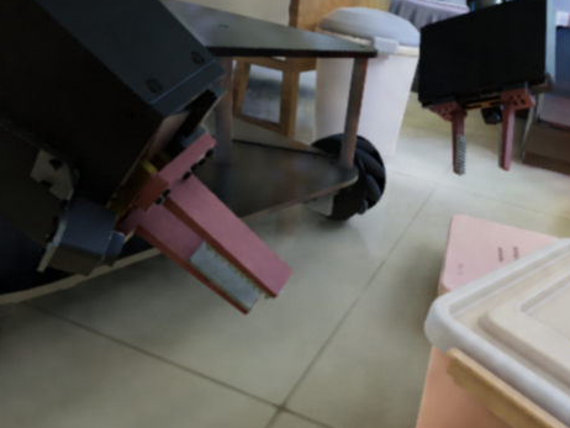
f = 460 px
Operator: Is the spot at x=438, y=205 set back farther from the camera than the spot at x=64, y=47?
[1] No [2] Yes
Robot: [2] Yes
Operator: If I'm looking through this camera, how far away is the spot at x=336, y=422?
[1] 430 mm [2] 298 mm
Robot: [1] 430 mm
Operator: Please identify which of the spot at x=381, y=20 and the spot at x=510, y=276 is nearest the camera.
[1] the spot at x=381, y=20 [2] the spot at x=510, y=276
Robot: [2] the spot at x=510, y=276
